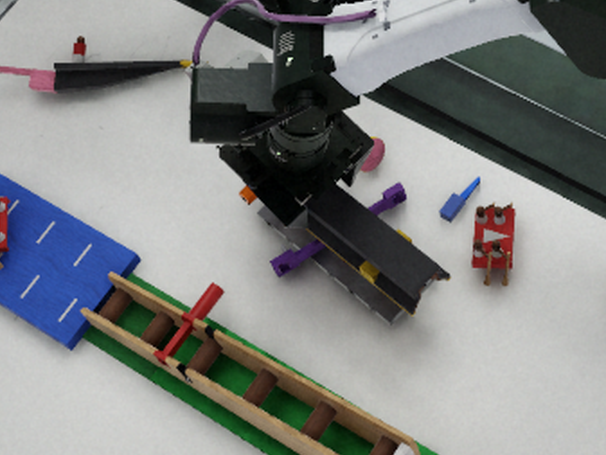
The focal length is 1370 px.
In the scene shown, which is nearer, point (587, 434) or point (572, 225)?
point (587, 434)

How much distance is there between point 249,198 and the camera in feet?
4.657

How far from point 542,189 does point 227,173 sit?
34.5cm

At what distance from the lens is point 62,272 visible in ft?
4.860

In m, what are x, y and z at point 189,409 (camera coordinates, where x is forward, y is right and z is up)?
(1.396, -0.116, -0.185)

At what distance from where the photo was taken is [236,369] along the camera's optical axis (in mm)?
1400

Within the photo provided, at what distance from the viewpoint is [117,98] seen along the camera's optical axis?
1601 mm

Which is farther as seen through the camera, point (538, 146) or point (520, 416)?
point (538, 146)

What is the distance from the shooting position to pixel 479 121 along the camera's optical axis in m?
1.487

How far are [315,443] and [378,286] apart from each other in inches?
6.94

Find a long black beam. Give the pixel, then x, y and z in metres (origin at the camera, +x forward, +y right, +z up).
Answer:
(412, 263), at (1.323, 0.106, -0.035)

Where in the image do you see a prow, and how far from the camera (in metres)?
(83,81), 1.592 metres

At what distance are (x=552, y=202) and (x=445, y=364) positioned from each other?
209 millimetres

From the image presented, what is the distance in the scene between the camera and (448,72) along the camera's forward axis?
1524 millimetres

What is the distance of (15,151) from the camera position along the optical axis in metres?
1.594

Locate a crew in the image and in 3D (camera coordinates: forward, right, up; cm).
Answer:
(497, 245), at (136.4, 19.3, -1.8)

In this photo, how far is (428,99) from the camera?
1.512m

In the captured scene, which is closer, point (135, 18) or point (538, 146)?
point (538, 146)

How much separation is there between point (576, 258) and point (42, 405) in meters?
0.572

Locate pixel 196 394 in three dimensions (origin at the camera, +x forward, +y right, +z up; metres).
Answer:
(1.395, -0.108, -0.170)
